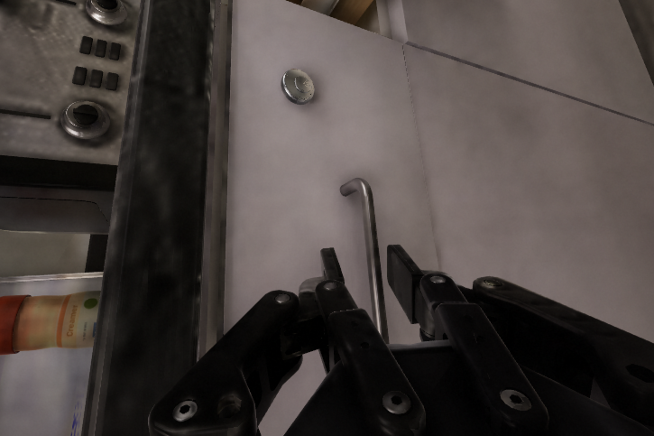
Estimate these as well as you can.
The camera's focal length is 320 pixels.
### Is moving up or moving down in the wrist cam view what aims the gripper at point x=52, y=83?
Up.

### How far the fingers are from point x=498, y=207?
18.2 centimeters.

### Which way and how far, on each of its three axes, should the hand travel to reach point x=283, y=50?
Left: 4.1 centimeters; up: 12.1 centimeters; forward: 8.7 centimeters.

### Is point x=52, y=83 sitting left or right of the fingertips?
Left.

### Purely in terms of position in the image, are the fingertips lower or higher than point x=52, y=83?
Lower.

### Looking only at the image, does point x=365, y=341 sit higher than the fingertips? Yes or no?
No.

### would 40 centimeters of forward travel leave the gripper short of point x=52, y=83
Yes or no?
No.

